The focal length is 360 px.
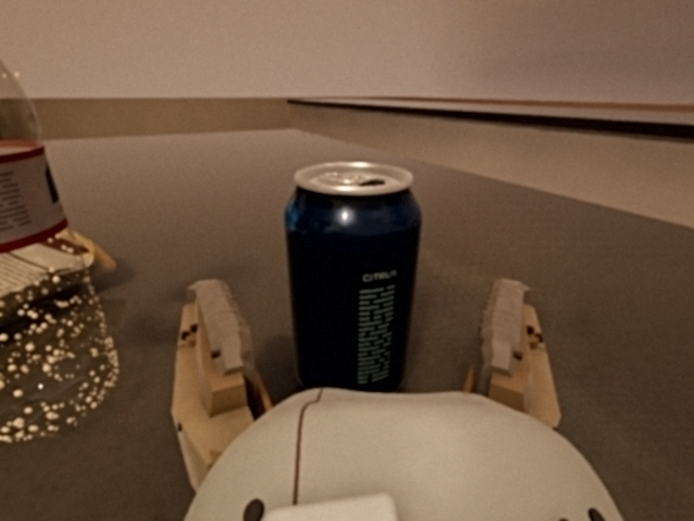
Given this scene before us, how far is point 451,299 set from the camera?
1.000ft

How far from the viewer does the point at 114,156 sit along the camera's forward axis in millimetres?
932

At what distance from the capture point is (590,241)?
0.423 metres

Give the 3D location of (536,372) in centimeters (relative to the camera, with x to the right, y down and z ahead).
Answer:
(6.0, 3.5, 11.5)

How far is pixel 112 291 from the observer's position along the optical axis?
1.027 ft

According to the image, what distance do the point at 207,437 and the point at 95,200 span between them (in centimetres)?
61.0

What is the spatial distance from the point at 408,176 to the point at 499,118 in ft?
4.364

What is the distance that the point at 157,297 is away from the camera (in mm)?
304

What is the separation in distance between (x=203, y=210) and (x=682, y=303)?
1.785 feet

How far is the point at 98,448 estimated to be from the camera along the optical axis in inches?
6.94

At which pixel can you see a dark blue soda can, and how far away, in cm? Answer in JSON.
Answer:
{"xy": [370, 296], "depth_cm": 15.9}

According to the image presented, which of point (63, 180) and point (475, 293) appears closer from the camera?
point (475, 293)

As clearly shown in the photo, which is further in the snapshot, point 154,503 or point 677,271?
point 677,271

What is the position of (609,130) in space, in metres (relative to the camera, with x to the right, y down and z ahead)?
(0.731, -0.360, 1.015)

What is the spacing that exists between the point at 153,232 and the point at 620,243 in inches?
21.59

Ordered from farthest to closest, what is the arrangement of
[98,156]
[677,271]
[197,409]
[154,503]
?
[98,156] > [677,271] > [154,503] > [197,409]

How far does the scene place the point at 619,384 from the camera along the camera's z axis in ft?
0.711

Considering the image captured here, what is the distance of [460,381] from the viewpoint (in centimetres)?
21.8
